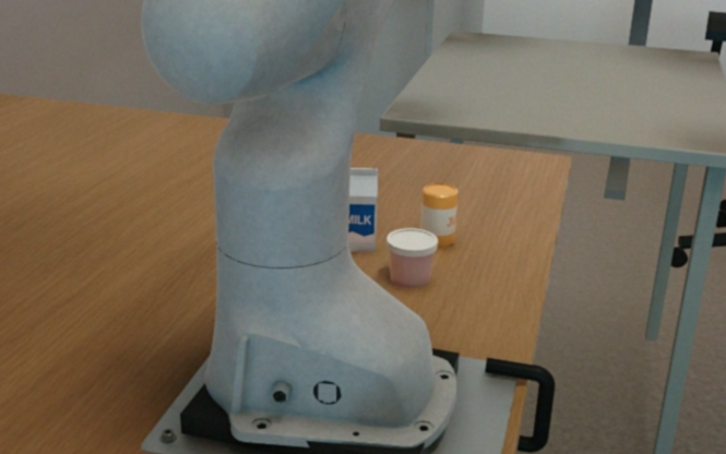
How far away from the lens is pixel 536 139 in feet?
5.26

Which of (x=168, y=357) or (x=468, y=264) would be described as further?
(x=468, y=264)

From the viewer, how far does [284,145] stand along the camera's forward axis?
0.73 metres

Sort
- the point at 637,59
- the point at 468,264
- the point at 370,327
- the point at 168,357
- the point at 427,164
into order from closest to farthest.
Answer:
the point at 370,327 < the point at 168,357 < the point at 468,264 < the point at 427,164 < the point at 637,59

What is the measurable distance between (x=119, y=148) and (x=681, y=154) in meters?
0.89

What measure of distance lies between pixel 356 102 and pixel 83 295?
1.455 feet

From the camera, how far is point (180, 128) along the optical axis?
1538mm

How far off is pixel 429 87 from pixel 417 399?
3.684 ft

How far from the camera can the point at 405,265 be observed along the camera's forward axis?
1050 millimetres

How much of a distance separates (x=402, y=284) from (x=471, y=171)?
1.238ft

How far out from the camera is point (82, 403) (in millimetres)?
852

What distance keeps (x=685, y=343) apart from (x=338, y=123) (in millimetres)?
1168

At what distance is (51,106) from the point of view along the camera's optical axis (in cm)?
162.5

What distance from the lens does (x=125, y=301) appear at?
1.02m

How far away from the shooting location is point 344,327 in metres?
0.77

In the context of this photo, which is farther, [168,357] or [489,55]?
[489,55]

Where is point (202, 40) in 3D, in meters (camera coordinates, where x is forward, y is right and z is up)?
(0.608, -0.102, 0.119)

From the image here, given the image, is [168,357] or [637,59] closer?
[168,357]

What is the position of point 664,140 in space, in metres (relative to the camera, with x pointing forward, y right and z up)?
(1.587, 0.499, 0.144)

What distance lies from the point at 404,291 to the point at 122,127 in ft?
2.25

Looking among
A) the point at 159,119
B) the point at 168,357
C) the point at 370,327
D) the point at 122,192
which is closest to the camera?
the point at 370,327

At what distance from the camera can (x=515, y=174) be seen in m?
1.39

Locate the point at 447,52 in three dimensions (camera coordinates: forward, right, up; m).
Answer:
(2.079, 0.183, 0.378)
